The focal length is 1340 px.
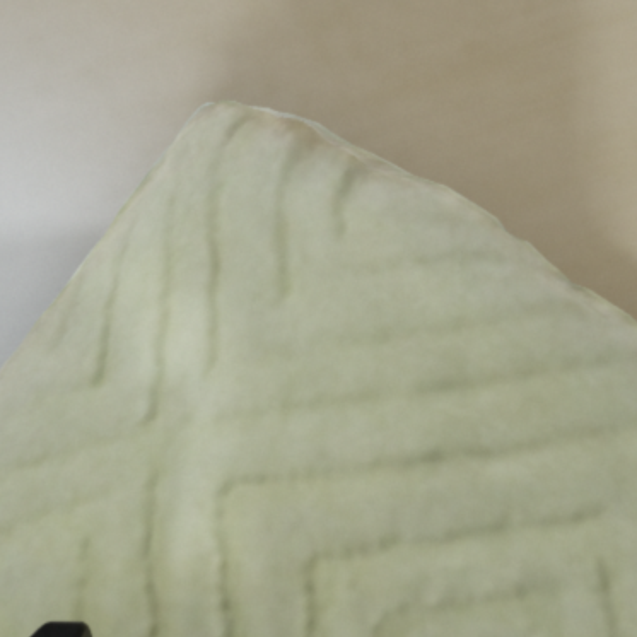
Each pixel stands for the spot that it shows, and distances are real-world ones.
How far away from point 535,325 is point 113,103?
12.3 cm

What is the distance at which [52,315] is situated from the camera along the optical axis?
0.226 metres

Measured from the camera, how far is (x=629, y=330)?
0.624ft

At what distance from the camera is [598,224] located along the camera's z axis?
10.27 inches

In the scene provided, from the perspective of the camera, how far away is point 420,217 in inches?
7.91

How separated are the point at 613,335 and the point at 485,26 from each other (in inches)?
4.37

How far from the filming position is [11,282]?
0.872 feet

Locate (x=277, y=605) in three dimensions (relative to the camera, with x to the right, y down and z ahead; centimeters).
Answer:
(-0.5, 3.8, 18.4)

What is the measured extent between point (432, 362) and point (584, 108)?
10.0 cm

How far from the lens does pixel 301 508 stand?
18.7cm

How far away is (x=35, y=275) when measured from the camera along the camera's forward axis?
0.266 meters

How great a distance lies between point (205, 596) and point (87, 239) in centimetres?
10.2

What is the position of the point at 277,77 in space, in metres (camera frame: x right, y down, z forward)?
(-0.009, -0.050, 0.278)

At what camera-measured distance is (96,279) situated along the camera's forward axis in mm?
224

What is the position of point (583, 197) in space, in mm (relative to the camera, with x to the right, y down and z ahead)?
(53, -24, 263)

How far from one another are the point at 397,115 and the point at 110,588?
0.123 meters

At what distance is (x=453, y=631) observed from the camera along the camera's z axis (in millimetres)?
182
